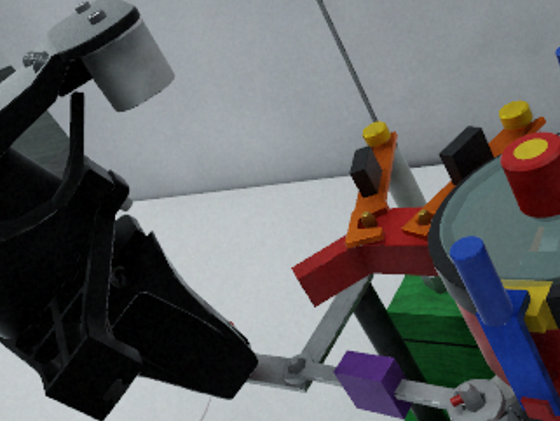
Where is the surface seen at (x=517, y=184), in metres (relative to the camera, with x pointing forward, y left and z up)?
(0.219, -0.071, 0.008)

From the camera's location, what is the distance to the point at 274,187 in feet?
2.268

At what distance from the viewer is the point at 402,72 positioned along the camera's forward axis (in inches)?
21.59

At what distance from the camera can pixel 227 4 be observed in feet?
1.909

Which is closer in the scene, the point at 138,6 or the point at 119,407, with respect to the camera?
the point at 119,407

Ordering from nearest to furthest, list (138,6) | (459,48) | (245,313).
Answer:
1. (459,48)
2. (245,313)
3. (138,6)

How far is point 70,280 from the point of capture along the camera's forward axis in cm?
23.2

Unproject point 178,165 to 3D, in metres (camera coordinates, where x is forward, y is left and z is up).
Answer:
(0.754, 0.105, 0.047)

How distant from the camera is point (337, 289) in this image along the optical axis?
294 millimetres

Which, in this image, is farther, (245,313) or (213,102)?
(213,102)

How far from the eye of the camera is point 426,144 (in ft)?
1.913

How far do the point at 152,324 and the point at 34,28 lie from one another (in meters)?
0.534

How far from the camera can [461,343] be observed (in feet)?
1.190

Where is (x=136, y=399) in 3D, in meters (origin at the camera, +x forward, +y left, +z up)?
(0.531, 0.104, -0.136)

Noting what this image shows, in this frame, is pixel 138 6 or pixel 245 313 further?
pixel 138 6

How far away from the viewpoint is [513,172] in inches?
8.53

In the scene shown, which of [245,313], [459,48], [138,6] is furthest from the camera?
[138,6]

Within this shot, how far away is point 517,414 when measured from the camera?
0.258 meters

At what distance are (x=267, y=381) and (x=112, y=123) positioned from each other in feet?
1.685

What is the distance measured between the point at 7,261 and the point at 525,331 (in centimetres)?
15.3

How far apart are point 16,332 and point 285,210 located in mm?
420

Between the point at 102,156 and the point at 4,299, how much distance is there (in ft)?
1.968

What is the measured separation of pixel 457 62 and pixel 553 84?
6.7 cm
